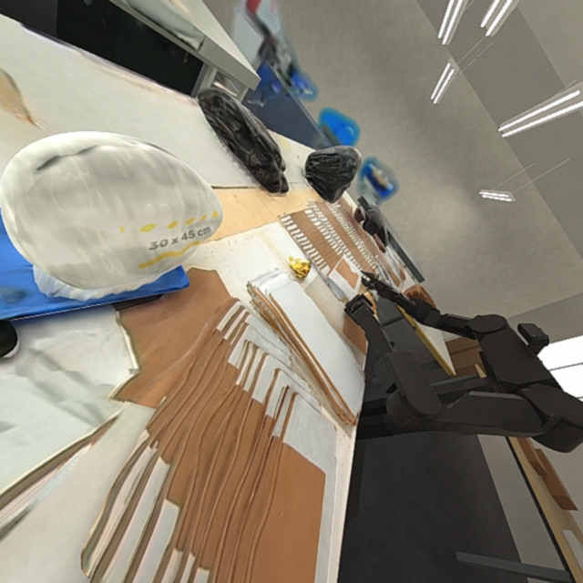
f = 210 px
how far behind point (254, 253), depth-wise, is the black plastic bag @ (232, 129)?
Along the optical axis, the black plastic bag @ (232, 129) is offset behind point (254, 253) by 177 mm.

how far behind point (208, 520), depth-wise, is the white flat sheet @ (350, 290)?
Along the optical axis, the white flat sheet @ (350, 290) is offset behind point (208, 520) by 717 mm.

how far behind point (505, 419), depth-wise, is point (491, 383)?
Along the optical axis, point (491, 383) is offset behind point (505, 419) by 293 mm.

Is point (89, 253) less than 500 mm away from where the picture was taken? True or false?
true

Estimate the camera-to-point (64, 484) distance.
The z-distance from the camera to point (64, 484) is 238 mm.

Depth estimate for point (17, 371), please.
The depth of point (17, 371) is 254 mm.

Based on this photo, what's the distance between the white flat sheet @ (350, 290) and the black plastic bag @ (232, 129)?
The vector from the white flat sheet @ (350, 290) to the black plastic bag @ (232, 129) has a length of 843 mm.

